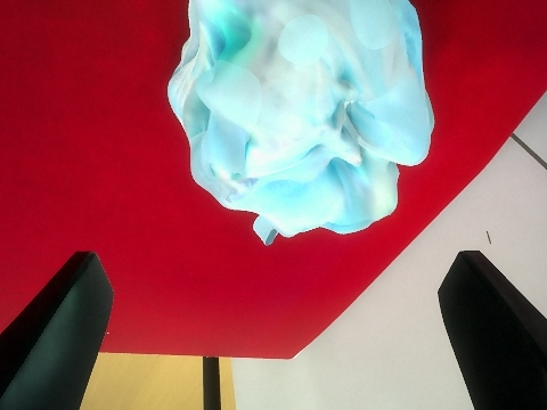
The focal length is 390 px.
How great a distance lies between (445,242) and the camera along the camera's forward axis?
15.84 inches

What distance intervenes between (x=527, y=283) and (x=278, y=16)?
30.2 cm

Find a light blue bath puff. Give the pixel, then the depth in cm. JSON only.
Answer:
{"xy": [340, 126], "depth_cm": 17.1}

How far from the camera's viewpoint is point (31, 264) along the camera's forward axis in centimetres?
34.4

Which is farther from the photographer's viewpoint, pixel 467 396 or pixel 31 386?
pixel 467 396

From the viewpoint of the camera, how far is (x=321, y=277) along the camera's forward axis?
44.4 centimetres

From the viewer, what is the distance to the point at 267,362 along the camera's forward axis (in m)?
0.68

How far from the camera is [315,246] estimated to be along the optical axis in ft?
1.32

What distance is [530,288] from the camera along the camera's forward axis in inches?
12.57

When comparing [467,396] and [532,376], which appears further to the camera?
[467,396]

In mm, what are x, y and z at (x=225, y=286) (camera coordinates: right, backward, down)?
(-53, -422, 89)

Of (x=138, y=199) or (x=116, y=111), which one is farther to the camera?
(x=138, y=199)

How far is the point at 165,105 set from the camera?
0.860 feet

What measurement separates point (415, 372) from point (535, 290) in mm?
150

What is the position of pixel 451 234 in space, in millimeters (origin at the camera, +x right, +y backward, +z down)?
(181, -397, 30)

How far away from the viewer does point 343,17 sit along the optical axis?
14.9cm

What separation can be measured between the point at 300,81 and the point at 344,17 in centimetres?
2.9

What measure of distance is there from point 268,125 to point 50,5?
0.15m
